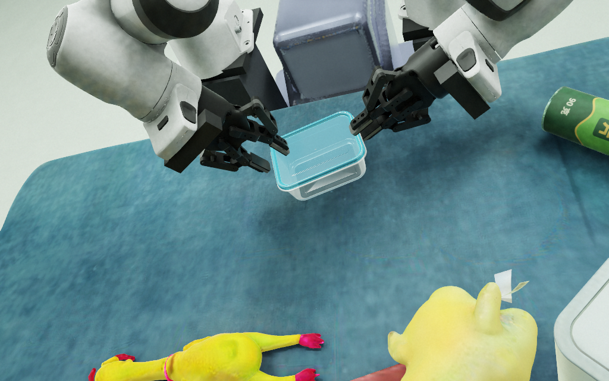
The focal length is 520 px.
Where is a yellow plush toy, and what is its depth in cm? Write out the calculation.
Location: (445, 328)
Endpoints: (407, 325), (537, 325)
Size in the image = 537 - 407 = 130 px
True size ≈ 13.3 cm
Distance = focal length * true size / size in the image = 520 * 13.3 / 130 = 53.2 cm
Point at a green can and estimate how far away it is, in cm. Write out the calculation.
Location: (580, 125)
Endpoints: (573, 141), (591, 94)
Size in the image = sqrt((591 - 573)^2 + (141 - 94)^2) = 50 px
True size ≈ 6.3 cm
Distance = focal length * true size / size in the image = 520 * 6.3 / 50 = 65.5 cm
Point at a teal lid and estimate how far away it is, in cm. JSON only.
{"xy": [307, 147], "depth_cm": 80.5}
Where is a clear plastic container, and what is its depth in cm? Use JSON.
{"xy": [344, 176], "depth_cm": 78.1}
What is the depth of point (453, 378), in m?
0.490
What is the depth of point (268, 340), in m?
0.675
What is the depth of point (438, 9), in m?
0.908
